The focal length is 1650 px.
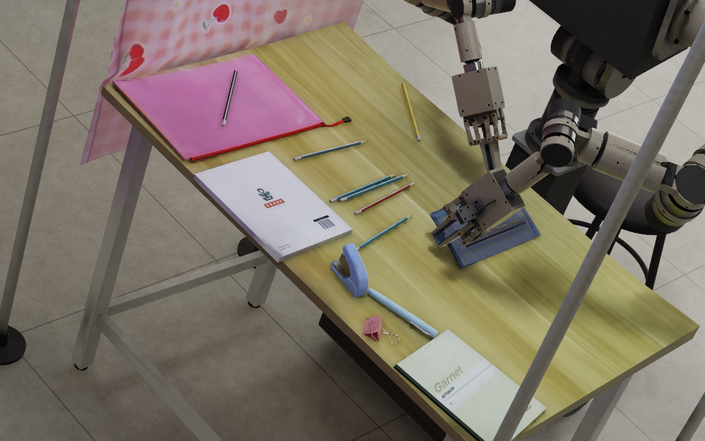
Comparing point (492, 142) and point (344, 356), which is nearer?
point (492, 142)

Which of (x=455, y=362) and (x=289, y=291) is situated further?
(x=289, y=291)

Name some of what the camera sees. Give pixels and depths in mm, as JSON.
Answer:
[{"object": "light blue stapler", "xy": [356, 282], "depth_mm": 2851}, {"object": "white book", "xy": [244, 196], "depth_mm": 2969}, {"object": "light blue pen", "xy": [410, 318], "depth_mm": 2844}, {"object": "pink folder", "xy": [162, 99], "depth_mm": 3132}, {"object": "notebook", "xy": [457, 373], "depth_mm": 2779}]

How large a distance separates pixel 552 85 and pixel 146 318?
1.80 m

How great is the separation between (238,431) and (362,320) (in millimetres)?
844

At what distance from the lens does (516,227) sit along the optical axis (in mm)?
3122

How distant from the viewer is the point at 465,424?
106.01 inches

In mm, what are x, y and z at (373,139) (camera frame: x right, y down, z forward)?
(41, -159, 3243)

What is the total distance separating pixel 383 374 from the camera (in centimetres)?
369.4

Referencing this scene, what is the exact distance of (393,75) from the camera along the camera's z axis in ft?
11.29

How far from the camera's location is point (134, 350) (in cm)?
341.7

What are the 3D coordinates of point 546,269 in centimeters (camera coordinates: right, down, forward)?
(36.4, 9.1, 308.5)

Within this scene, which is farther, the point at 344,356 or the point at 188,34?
the point at 344,356

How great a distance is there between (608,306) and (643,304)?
7.6 cm

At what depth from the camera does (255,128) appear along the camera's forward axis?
3150 mm

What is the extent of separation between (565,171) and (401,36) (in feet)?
5.54

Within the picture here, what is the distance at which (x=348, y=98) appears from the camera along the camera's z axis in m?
3.33

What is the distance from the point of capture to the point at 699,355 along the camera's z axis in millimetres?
4246
